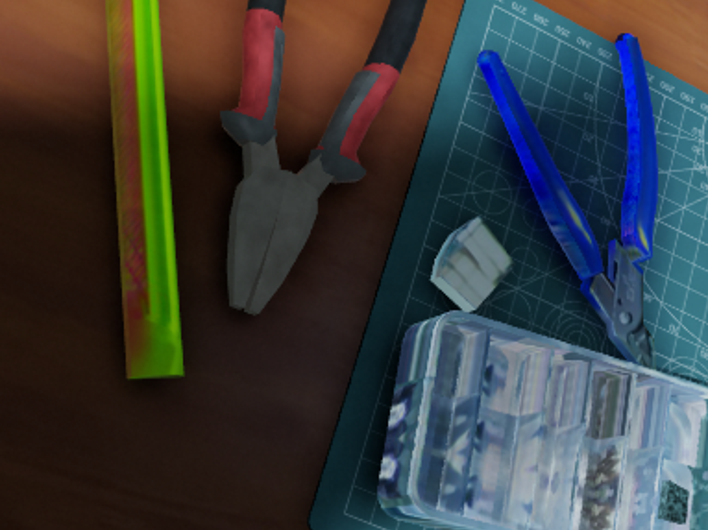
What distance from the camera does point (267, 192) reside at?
501 millimetres

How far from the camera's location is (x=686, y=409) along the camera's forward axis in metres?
0.56

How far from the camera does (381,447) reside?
1.676ft

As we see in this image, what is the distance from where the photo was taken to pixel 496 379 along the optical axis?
531 mm

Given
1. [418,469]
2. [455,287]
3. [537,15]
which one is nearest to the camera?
[418,469]

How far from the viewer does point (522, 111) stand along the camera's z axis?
0.55 metres

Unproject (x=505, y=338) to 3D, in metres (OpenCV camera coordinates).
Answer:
(0.052, 0.026, 0.522)

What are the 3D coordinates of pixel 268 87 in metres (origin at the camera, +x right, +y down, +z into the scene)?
(-0.029, -0.060, 0.507)

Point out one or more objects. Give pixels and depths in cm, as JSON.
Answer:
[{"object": "clear parts box", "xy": [540, 414], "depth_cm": 51.8}, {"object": "blue handled cutters", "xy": [627, 324], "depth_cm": 55.8}, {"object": "lime green stick", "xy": [141, 6], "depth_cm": 49.8}, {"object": "whitish connector block", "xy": [463, 250], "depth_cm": 53.2}]

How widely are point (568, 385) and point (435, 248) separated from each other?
68 millimetres

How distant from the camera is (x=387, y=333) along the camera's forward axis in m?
0.52

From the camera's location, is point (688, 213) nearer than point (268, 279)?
No

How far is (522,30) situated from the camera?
0.57 m

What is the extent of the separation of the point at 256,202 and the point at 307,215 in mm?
19

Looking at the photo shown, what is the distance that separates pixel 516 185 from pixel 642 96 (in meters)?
0.06

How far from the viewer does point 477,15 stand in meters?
0.56

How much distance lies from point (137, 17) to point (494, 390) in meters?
0.18

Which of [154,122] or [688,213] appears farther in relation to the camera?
[688,213]
